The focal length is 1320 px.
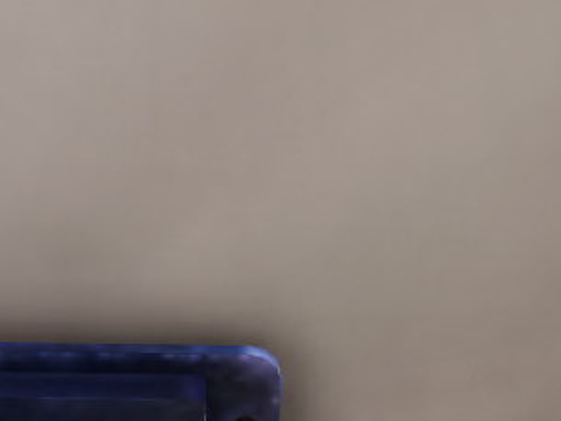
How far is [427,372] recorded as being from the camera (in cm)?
11.6

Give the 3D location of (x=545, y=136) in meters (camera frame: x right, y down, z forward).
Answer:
(0.021, -0.006, 0.106)

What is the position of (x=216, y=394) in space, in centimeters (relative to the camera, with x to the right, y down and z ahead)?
(-0.5, 1.5, 11.0)

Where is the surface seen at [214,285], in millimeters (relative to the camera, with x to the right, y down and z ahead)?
(-6, 6, 111)

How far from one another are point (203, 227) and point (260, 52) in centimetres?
1.6

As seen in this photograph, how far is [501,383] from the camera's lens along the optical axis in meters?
0.117

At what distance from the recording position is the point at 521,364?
0.381 feet

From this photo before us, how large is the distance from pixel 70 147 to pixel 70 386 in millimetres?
19

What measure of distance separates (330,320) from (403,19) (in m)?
0.027

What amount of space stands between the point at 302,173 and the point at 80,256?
0.020 m

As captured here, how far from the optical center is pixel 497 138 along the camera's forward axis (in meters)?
0.106

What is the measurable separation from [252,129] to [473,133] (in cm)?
1.7

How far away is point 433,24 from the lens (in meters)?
0.101

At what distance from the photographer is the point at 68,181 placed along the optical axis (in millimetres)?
106

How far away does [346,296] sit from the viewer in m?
0.112

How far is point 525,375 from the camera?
0.383ft

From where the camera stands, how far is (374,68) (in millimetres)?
103
